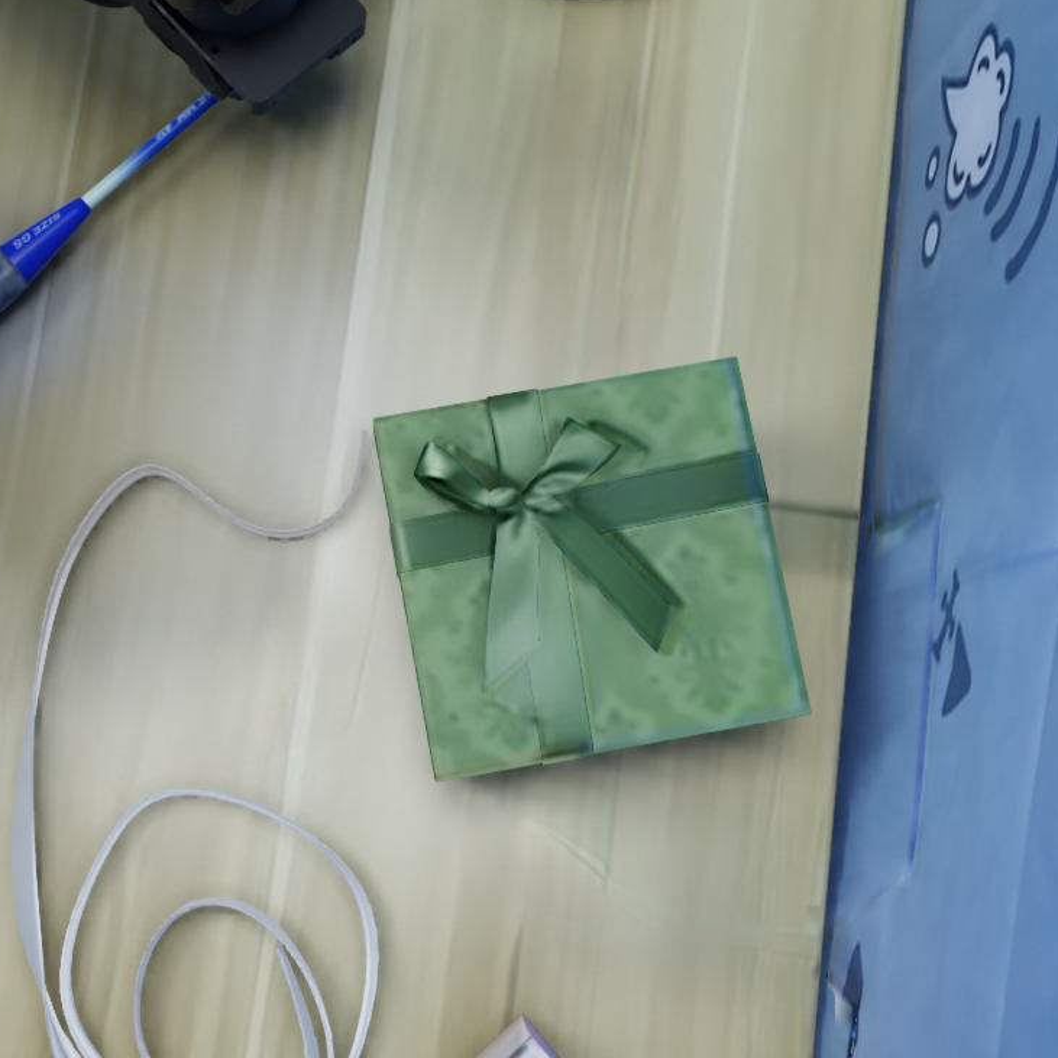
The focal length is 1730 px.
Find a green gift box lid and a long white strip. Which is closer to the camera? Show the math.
Green gift box lid: pixel (570, 644), depth ≈ 70.3 cm
Long white strip: pixel (25, 840), depth ≈ 77.3 cm
Compare the depths: 70.3 < 77.3
Closer to the camera: green gift box lid
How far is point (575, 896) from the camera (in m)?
0.784
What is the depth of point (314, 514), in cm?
80.8
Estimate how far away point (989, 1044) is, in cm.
55.9
